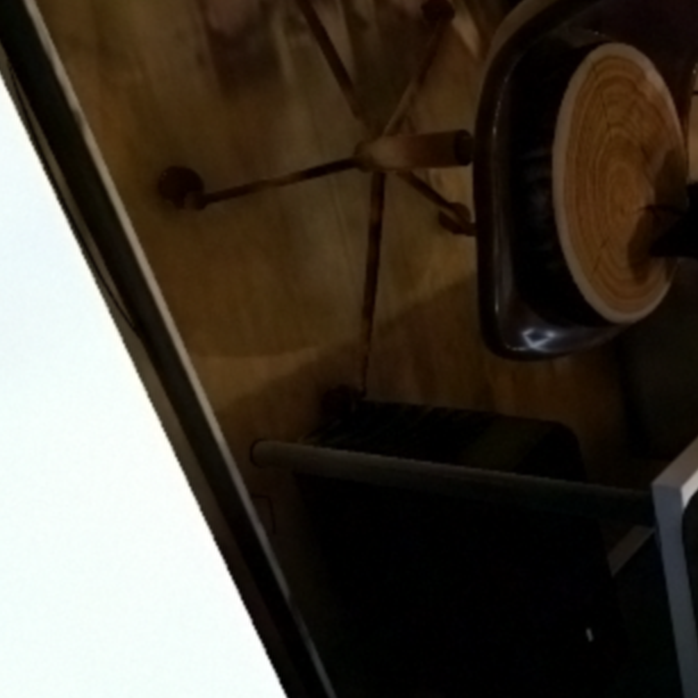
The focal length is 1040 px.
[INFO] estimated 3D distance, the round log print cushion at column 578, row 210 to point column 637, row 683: 1.13 m
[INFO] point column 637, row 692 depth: 1.92 m
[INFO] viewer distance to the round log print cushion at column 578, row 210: 1.22 m
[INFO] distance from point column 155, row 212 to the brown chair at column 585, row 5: 0.66 m
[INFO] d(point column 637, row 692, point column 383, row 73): 1.23 m
